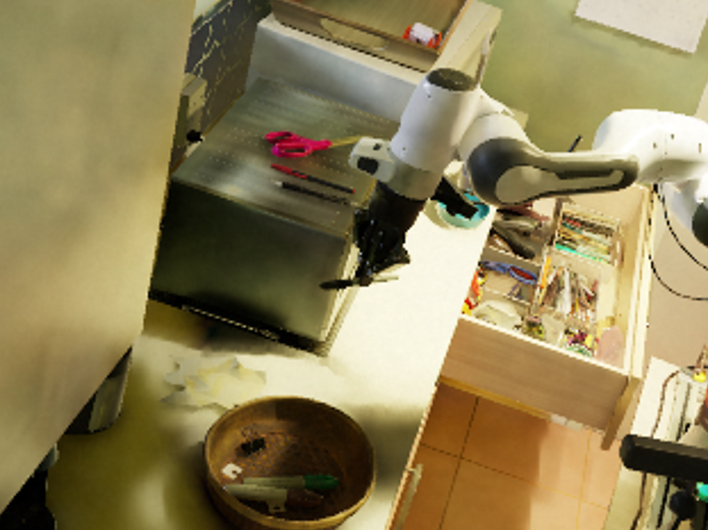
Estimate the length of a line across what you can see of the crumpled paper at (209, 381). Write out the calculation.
Real span ≈ 15.9 cm
Opposite edges: (164, 378), (266, 385)
Span in the image = √((266 − 164)² + (385 − 378)²) = 102 px
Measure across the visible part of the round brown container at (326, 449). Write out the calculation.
Real span ≈ 24.9 cm
Opposite edges: (204, 468), (375, 468)
Span in the image = 375 − 204 = 171 px
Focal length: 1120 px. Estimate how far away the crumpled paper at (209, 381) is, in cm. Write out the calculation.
Depth = focal length × real span / span in the image = 1120 × 15.9 / 102 = 174.6 cm
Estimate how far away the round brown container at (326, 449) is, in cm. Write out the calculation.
Depth = focal length × real span / span in the image = 1120 × 24.9 / 171 = 163.1 cm
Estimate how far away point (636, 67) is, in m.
2.78
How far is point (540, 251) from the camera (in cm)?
269.0
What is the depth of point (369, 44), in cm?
226.8
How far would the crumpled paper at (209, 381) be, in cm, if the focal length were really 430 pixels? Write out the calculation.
Depth = focal length × real span / span in the image = 430 × 15.9 / 102 = 67.0 cm
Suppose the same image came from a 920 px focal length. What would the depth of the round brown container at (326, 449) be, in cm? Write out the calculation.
Depth = focal length × real span / span in the image = 920 × 24.9 / 171 = 134.0 cm
